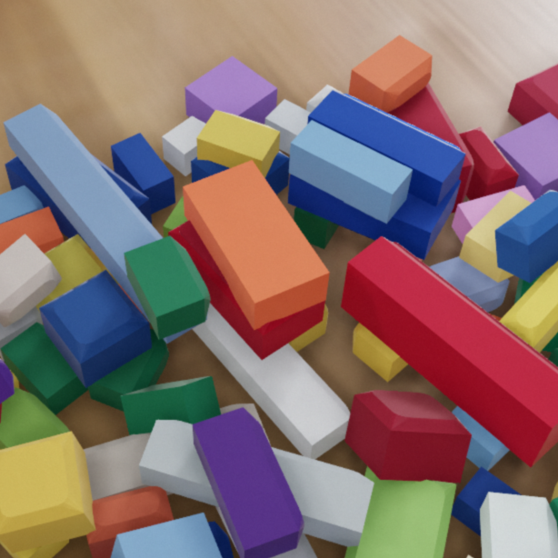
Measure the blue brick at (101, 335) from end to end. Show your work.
Actual size ≈ 1.9 cm
Edge pixels: (72, 288), (120, 366)
Apparent size = √((120 − 72)² + (366 − 288)²) = 92 px
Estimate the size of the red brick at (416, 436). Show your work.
Actual size ≈ 2.3 cm
Edge pixels: (346, 432), (470, 440)
Apparent size = √((470 − 346)² + (440 − 432)²) = 124 px
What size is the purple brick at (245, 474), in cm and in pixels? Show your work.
Actual size ≈ 2.5 cm
Edge pixels: (221, 414), (278, 554)
Apparent size = √((278 − 221)² + (554 − 414)²) = 151 px
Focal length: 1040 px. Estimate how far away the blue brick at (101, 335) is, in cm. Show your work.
Distance from the camera = focal length × actual size / apparent size = 1040 × 1.9 / 92 = 21.5 cm
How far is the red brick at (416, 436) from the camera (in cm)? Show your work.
Distance from the camera = focal length × actual size / apparent size = 1040 × 2.3 / 124 = 19.3 cm
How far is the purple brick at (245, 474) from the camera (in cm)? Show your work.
Distance from the camera = focal length × actual size / apparent size = 1040 × 2.5 / 151 = 17.2 cm
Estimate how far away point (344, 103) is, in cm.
22.3
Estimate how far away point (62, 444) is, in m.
0.187
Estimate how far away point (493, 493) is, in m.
0.181
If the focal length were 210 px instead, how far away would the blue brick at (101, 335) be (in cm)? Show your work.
Distance from the camera = focal length × actual size / apparent size = 210 × 1.9 / 92 = 4.3 cm
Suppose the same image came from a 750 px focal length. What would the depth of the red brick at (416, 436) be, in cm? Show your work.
Distance from the camera = focal length × actual size / apparent size = 750 × 2.3 / 124 = 13.9 cm
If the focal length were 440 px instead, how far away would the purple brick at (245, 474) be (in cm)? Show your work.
Distance from the camera = focal length × actual size / apparent size = 440 × 2.5 / 151 = 7.3 cm
